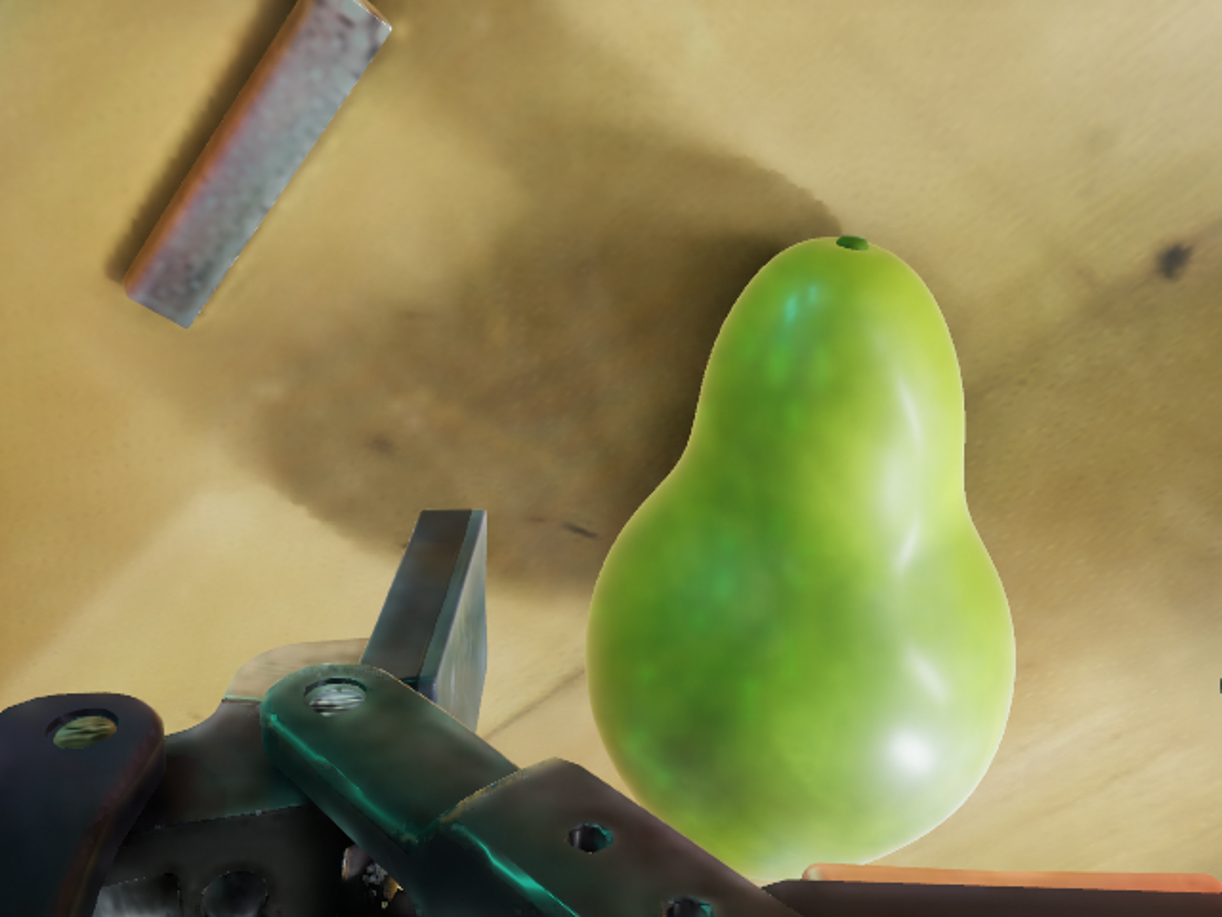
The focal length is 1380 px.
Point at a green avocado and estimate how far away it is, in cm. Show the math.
Pixel: (760, 650)
Edges: (590, 603), (973, 523)
Size in pixels = √((973 − 590)² + (603 − 523)²) = 391 px
Actual size ≈ 5.5 cm
Distance = focal length × actual size ÷ size in pixels = 1380 × 5.5 ÷ 391 = 19.4 cm
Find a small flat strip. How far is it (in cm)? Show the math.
Pixel: (266, 157)
Edges: (216, 128), (289, 177)
Size in pixels = √((289 − 216)² + (177 − 128)²) = 88 px
Actual size ≈ 1.1 cm
Distance = focal length × actual size ÷ size in pixels = 1380 × 1.1 ÷ 88 = 17.3 cm
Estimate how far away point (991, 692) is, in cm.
19.0
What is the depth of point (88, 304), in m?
0.206
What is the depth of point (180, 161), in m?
0.190
